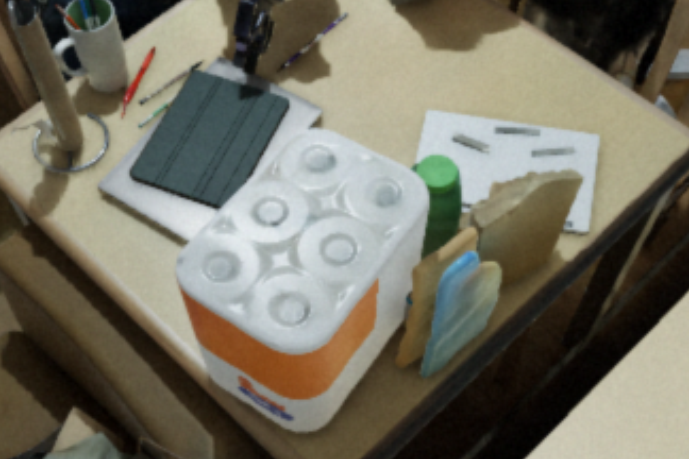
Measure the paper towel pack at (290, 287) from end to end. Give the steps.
Physical size ≈ 40.2 cm
Edges: (219, 386), (385, 157)
Size in the image = sqrt((385 - 219)^2 + (386 - 157)^2) = 283 px
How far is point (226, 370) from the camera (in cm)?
127.4
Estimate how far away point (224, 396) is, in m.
1.38
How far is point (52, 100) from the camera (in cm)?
146.1
